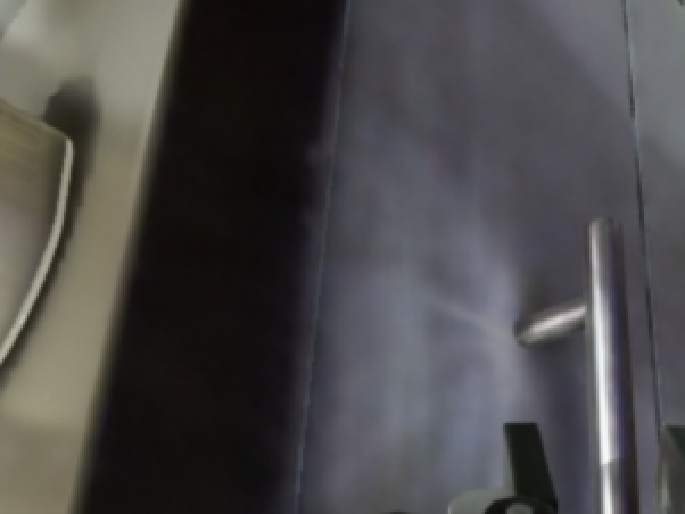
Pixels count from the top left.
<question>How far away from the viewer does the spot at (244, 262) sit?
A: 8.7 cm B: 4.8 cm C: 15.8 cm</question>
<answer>C</answer>
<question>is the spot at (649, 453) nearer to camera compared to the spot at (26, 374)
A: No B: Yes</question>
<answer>A</answer>
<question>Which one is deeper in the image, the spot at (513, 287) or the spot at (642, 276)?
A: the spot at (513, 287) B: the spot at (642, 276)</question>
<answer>B</answer>
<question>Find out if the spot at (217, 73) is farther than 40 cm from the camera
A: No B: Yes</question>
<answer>A</answer>
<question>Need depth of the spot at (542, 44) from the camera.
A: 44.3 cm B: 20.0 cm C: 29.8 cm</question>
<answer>C</answer>
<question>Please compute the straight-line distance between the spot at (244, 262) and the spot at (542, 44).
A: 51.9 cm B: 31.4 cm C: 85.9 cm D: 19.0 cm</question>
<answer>D</answer>
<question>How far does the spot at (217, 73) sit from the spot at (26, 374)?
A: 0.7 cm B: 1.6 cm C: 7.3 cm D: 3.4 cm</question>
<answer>C</answer>
